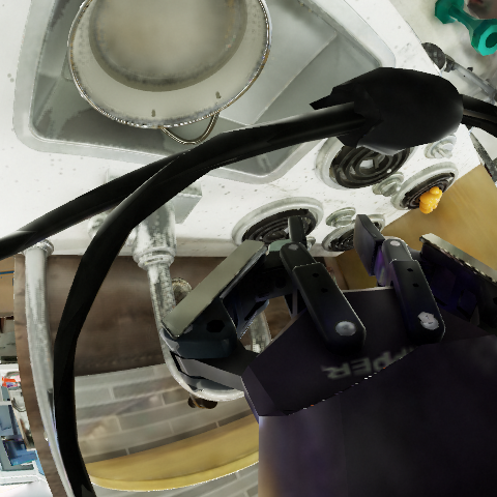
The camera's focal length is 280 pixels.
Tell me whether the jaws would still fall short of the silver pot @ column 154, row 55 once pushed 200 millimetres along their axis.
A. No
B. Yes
A.
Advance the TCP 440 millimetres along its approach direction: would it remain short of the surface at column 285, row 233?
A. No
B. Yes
A.
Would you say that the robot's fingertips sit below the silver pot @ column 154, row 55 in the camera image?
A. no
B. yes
B.
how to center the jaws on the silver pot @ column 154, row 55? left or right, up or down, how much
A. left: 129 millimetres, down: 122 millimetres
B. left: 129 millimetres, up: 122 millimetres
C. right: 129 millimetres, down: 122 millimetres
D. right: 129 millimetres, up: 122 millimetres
B.
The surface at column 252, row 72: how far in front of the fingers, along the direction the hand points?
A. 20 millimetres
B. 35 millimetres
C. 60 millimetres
C.
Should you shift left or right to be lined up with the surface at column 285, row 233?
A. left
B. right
A.
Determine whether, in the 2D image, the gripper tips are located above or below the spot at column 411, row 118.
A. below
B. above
A.
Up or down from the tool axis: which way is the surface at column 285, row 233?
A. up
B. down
B.
